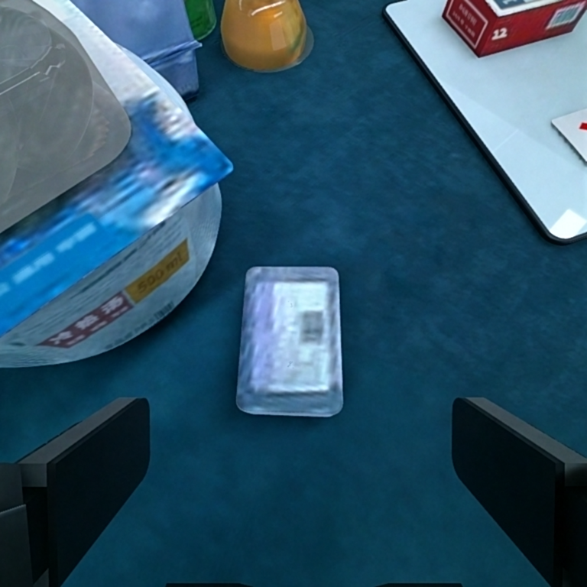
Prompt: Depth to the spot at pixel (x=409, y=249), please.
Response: Its depth is about 9.9 in.

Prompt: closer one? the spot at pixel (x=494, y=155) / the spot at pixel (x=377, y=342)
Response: The nearer one is the spot at pixel (x=377, y=342).

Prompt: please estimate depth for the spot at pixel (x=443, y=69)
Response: Approximately 12.4 in.

